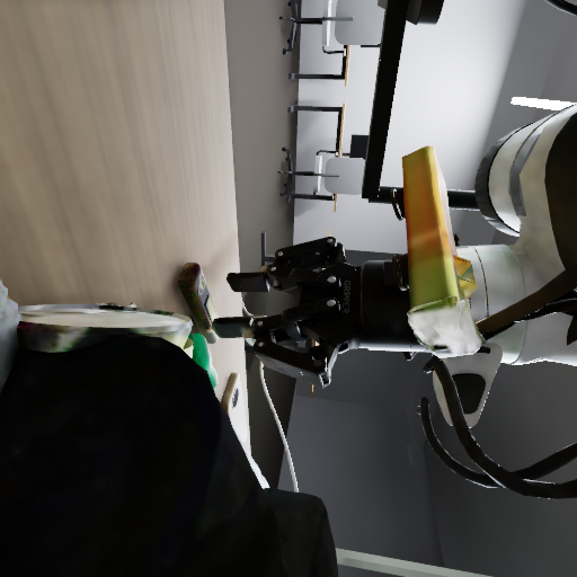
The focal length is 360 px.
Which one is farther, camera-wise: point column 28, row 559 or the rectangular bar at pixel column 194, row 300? The rectangular bar at pixel column 194, row 300
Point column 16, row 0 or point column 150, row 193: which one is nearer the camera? Point column 16, row 0
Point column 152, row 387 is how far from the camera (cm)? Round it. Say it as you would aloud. Eleven centimetres
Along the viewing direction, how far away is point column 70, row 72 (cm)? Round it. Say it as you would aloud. Sixteen centimetres
